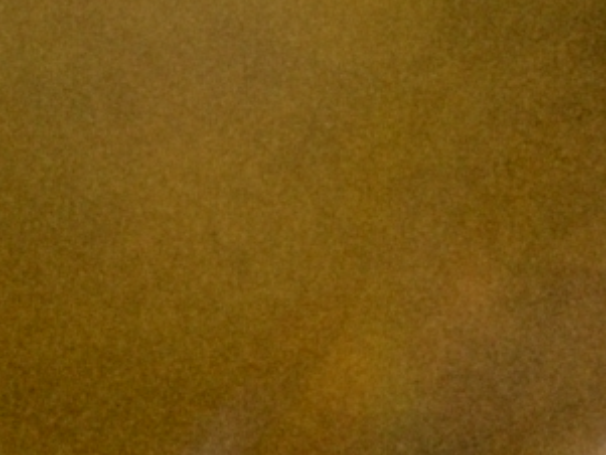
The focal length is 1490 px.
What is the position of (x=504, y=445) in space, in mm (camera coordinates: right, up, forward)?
(12, -13, 92)

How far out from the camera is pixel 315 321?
8.6 centimetres

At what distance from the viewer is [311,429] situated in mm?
87

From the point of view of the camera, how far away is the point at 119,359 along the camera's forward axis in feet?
0.287

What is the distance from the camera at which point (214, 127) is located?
91mm

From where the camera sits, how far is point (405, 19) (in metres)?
0.095

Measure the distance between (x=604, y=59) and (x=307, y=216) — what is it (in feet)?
0.082

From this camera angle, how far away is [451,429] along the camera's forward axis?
90mm

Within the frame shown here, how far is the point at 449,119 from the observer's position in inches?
3.61

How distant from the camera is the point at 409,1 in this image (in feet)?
0.313

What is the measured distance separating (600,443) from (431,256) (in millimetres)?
20

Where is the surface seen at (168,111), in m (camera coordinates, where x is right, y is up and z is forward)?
(-0.008, 0.007, 0.092)

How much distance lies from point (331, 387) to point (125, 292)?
0.044 feet

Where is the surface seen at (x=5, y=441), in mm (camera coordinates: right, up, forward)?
(-18, -13, 88)

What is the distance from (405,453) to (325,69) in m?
0.024

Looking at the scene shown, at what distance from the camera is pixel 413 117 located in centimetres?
9.1
